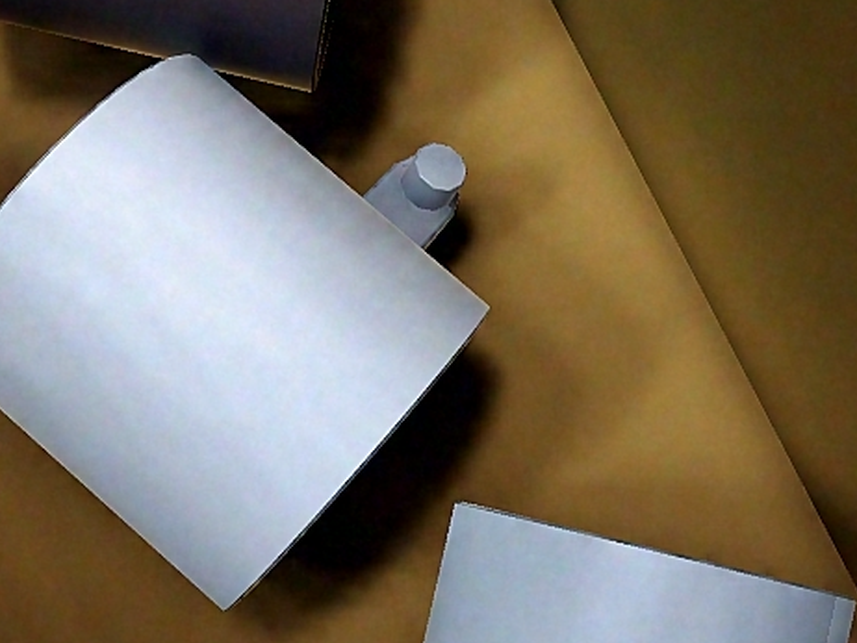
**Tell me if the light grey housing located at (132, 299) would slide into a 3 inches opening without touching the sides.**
yes

